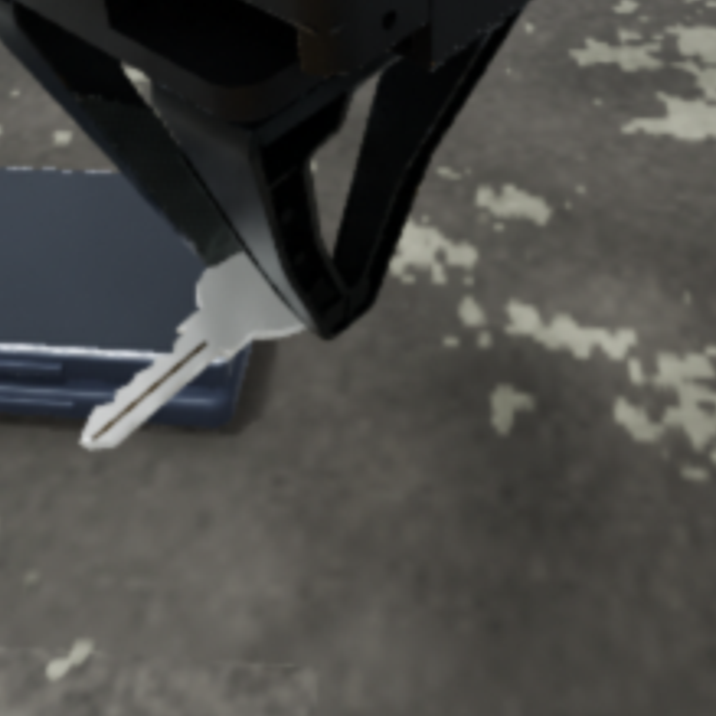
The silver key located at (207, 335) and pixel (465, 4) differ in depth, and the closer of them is pixel (465, 4).
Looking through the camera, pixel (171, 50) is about 16.0 centimetres away.
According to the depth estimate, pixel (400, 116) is 21.0 centimetres from the camera.
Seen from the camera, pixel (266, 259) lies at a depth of 20.4 centimetres.
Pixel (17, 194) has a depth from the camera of 33.8 centimetres.
